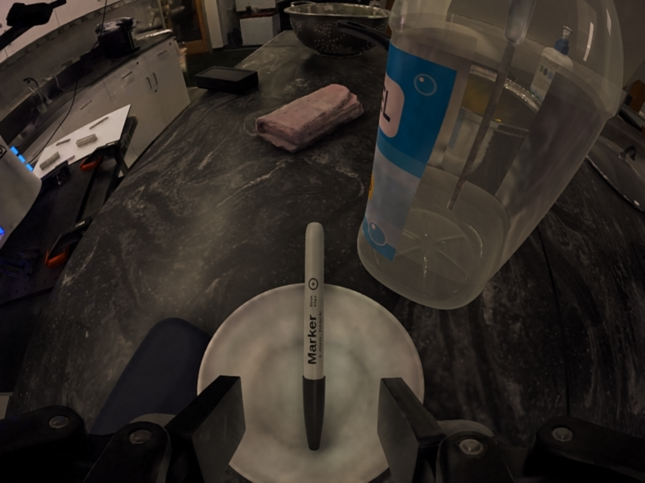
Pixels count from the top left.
Prompt: need distance the spot at pixel [346, 464] to the steel pot @ [349, 27]
Measure in mm.
Response: 463

Prompt: Tell me how far it is between the black rectangular block @ [216, 83] and the pink cloth @ [298, 121]. Measure in mm.
Response: 244

Prompt: How far from the marker @ [317, 371] is the clear bottle @ [533, 88]? Measure in mm.
Response: 160

Prompt: Find the depth of the black rectangular block @ [216, 83]. Measure in mm.
Response: 420

